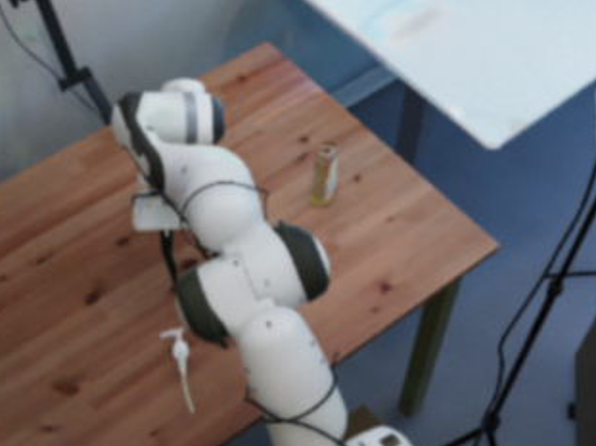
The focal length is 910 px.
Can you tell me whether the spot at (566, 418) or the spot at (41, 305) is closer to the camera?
the spot at (41, 305)
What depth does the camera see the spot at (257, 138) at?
roughly 195 cm
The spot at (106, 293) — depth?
roughly 170 cm
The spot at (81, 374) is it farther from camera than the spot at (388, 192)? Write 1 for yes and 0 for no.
0
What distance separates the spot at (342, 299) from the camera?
roughly 170 cm
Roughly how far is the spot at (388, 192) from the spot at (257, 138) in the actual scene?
roughly 30 cm
